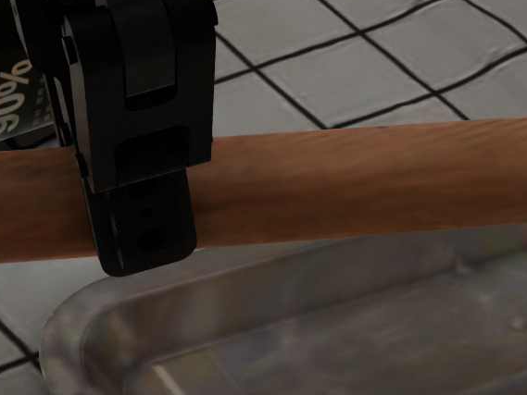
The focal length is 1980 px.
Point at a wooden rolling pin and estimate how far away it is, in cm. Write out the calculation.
Location: (226, 191)
Edge pixels: (452, 121), (460, 228)
Apparent size = sqrt((460 - 452)**2 + (228 - 121)**2) = 107 px
Physical size ~ 2.5 cm
Distance from the camera = focal length * physical size / apparent size = 1980 * 2.5 / 107 = 46.3 cm
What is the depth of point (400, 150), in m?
0.457
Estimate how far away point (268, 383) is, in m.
0.536
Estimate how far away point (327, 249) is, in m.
0.557
